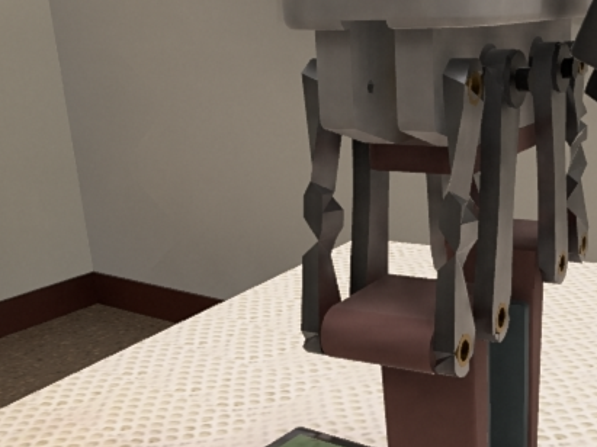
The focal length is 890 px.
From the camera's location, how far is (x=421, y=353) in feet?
0.50

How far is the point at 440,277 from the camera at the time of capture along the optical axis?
150mm

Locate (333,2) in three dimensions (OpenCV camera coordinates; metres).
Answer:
(0.006, -0.036, 0.148)

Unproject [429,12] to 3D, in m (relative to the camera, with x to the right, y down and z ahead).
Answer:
(0.021, -0.033, 0.140)

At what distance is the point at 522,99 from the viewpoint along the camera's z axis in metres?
0.16

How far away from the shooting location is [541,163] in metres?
0.19

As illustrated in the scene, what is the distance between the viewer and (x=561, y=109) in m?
0.19

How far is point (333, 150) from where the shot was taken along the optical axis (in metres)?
0.17

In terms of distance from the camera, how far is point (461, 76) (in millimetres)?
145

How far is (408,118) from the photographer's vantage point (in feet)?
0.49

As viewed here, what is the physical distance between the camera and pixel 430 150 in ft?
0.54
